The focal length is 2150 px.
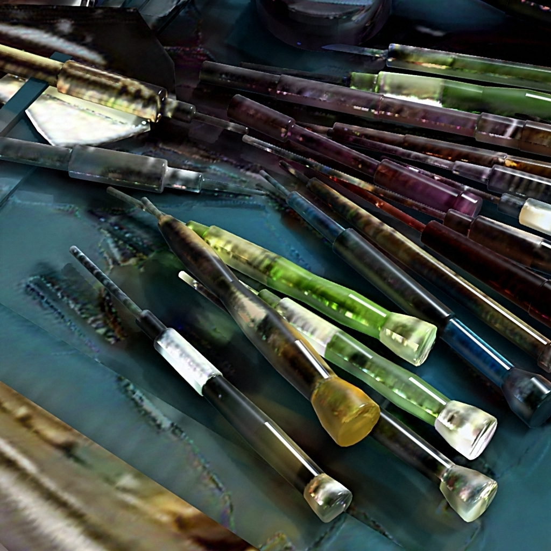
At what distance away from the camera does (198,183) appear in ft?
2.032

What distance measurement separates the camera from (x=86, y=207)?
621mm

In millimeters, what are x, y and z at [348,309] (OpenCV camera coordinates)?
(20, 9, 589)

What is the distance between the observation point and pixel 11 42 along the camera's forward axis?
651mm

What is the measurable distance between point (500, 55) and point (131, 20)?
0.113 metres

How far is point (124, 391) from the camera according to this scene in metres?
0.581

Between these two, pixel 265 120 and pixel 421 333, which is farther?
pixel 265 120

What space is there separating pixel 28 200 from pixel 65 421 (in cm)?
7.8

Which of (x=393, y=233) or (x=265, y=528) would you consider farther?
(x=393, y=233)

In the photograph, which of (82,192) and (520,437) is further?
(82,192)

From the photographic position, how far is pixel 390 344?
1.918 feet

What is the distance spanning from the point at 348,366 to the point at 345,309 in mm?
18

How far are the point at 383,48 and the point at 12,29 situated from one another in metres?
0.113

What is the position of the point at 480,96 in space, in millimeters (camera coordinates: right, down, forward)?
(61, -53, 638)

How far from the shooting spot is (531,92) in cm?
63.7

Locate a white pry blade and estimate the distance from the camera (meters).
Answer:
[62, 124], 0.634 meters

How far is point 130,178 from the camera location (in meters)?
0.619

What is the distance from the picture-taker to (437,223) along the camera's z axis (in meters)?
0.608
